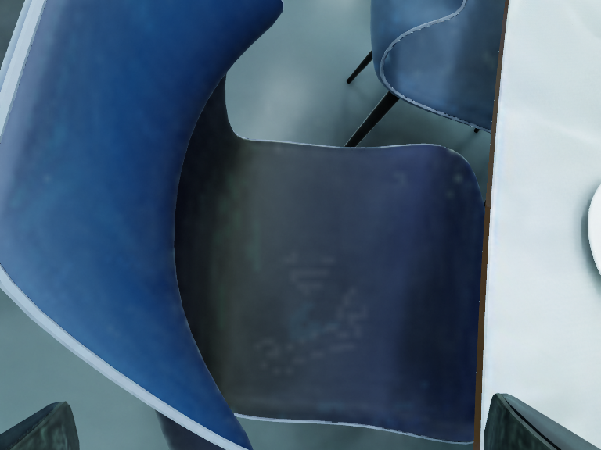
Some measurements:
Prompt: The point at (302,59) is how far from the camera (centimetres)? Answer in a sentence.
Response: Along the camera's viewing axis, the point at (302,59) is 132.4 centimeters out.

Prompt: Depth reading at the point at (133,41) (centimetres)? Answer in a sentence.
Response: The camera is separated from the point at (133,41) by 36.5 centimeters.

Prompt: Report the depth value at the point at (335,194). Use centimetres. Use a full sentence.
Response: The distance from the camera to the point at (335,194) comes out to 66.3 centimeters.

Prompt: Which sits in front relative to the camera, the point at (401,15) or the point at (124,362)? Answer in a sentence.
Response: Checking the point at (401,15) against the point at (124,362), the one with less depth is the point at (124,362).

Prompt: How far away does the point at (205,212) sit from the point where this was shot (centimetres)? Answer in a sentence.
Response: The point at (205,212) appears at a camera distance of 59.3 centimeters.

